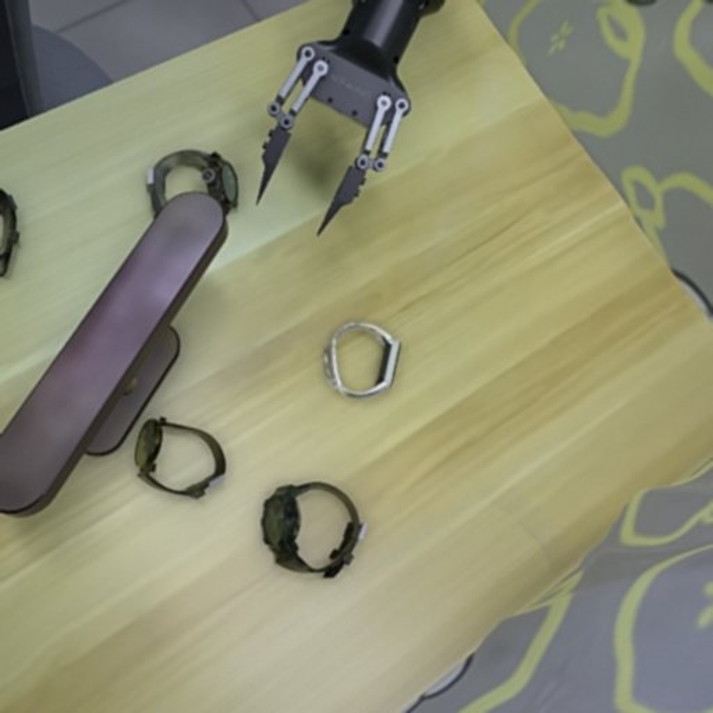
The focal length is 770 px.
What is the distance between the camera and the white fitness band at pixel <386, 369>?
Around 67.6 cm.
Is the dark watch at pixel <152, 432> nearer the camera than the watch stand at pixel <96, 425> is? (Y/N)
N
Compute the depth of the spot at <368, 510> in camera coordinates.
65.9 cm, roughly.
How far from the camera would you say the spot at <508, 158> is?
About 78.3 cm.
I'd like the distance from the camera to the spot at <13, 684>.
About 56.7 cm from the camera.
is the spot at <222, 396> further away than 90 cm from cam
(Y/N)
N
